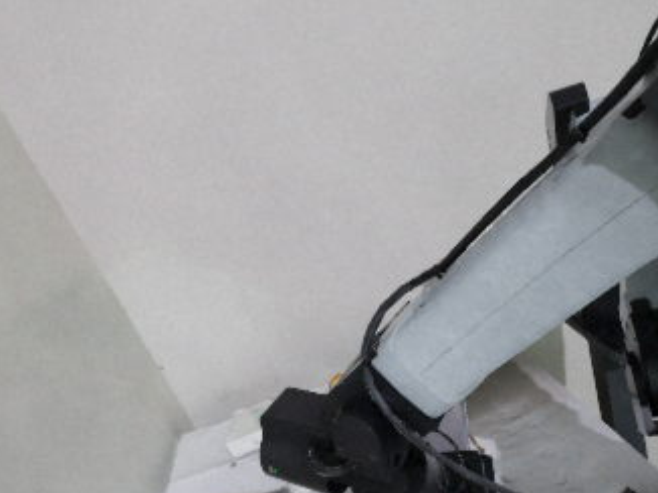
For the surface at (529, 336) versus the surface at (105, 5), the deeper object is the surface at (105, 5).
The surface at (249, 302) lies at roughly 95.7 cm from the camera.
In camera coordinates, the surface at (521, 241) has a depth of 24.2 cm.
